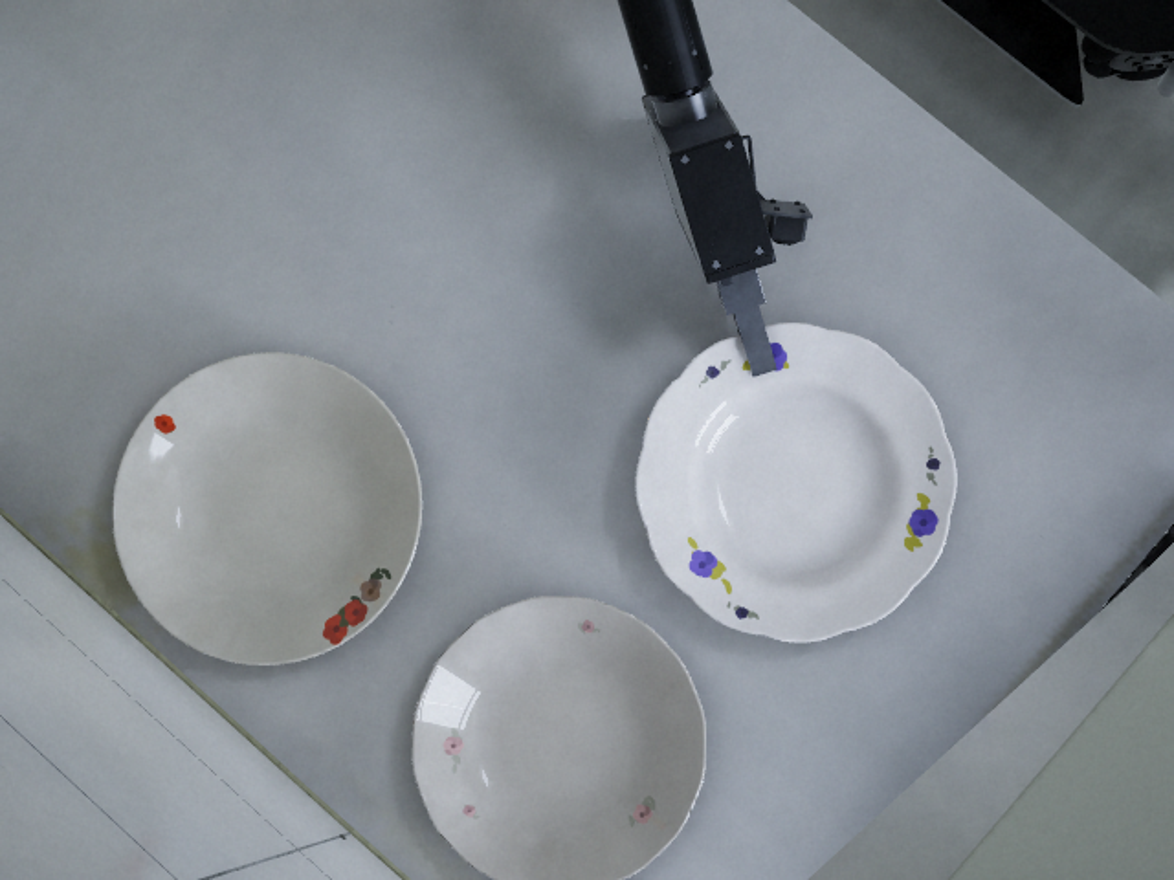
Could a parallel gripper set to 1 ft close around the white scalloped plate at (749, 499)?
Yes.
